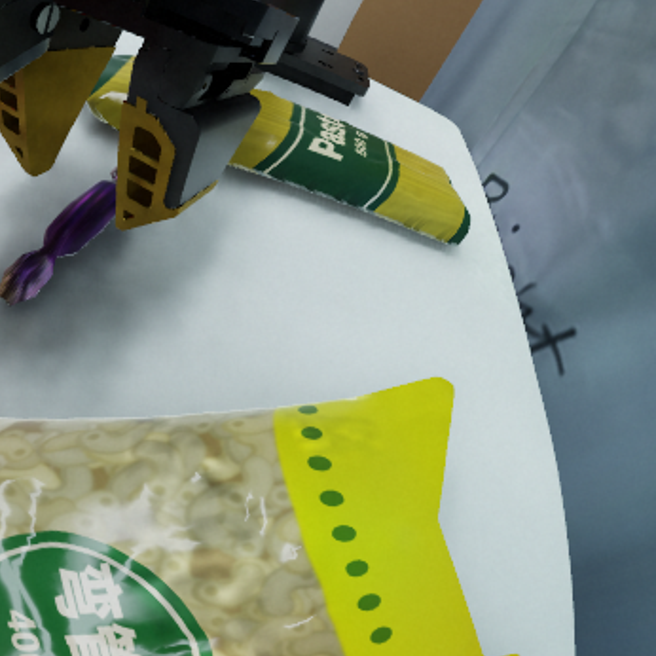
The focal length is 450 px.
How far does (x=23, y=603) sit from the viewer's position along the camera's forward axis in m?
0.067

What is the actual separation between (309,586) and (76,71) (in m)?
0.188

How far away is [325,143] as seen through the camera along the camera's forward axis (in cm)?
25.6

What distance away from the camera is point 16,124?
13.6 cm

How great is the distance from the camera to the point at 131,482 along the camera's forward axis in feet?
0.304

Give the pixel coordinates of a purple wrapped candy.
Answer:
(19, 279)

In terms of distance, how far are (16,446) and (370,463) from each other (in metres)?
0.101

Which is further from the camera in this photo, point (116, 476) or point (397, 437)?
point (397, 437)

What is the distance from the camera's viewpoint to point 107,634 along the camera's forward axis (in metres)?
0.072

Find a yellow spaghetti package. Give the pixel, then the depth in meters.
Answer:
[313,137], 0.254 meters

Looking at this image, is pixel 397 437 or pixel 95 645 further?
pixel 397 437

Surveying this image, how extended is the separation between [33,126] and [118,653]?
169mm

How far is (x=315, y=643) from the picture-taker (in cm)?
8.8

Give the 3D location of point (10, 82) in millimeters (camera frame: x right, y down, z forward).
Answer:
(-111, -84, 114)

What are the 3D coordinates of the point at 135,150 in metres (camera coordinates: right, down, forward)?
(-0.058, -0.054, 0.122)

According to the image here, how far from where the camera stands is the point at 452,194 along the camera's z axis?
29.2 centimetres

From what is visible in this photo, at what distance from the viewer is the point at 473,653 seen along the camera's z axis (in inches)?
4.93

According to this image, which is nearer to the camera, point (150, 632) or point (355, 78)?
point (150, 632)
